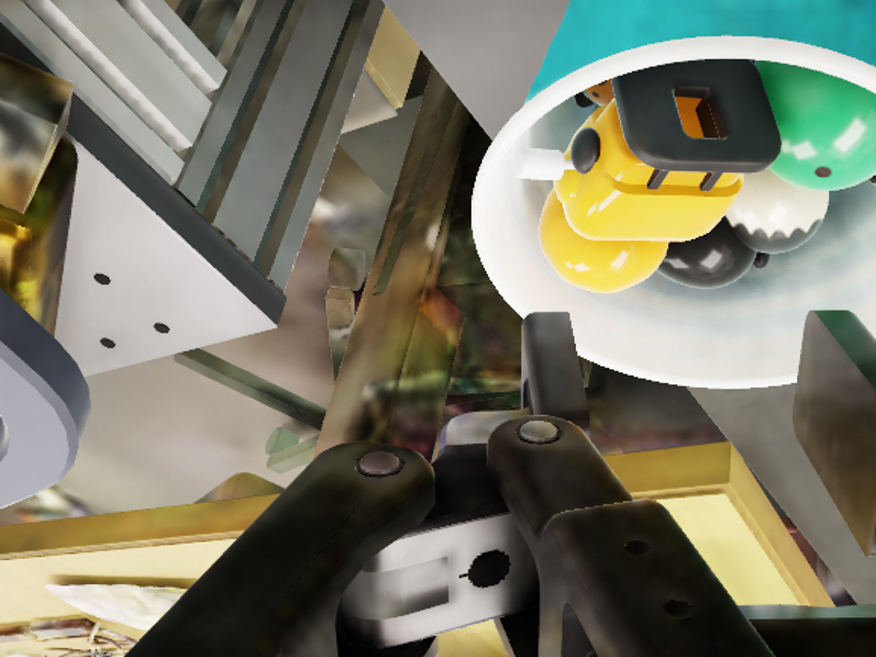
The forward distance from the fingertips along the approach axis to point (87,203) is 0.128m.
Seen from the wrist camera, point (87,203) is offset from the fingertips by 0.137m to the left.
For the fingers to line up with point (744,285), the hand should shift 0.032m to the right.
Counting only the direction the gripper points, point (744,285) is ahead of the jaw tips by 0.082m.
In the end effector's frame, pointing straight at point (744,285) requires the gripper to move down.
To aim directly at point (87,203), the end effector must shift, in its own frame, down.
